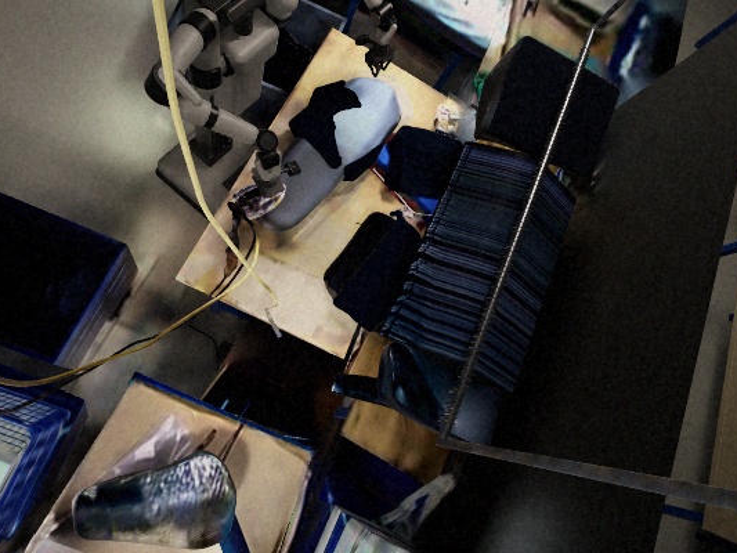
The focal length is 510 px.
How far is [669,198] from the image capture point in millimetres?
1532

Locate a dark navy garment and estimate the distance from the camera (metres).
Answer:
(331,97), 1.967 metres

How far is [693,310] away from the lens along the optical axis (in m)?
1.226

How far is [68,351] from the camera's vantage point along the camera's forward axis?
196.6cm

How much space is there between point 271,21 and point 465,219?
2.775ft

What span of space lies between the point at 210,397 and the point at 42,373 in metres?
0.867

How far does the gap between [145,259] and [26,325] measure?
22.03 inches

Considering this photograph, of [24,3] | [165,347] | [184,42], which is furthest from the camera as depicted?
[24,3]

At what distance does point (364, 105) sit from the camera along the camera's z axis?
2.002m

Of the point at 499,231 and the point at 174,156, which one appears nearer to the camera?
the point at 499,231

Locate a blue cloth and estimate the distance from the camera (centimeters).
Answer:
(393, 161), 203.4 centimeters

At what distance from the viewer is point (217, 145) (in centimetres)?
227.1

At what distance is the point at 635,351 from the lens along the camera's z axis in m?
1.334

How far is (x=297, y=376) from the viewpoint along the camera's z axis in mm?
2025

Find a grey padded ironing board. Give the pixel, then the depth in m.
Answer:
[376, 122], 1.998 m

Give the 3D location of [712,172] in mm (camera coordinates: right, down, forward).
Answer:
(961, -291, 1416)

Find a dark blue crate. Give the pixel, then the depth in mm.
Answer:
(33, 300), 2240 mm

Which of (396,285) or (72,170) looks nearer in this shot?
(396,285)

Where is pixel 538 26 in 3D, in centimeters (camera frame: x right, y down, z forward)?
(88.0, -129.2, 262.7)

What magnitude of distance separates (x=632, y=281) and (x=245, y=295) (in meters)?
1.257

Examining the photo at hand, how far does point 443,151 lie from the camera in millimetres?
2121
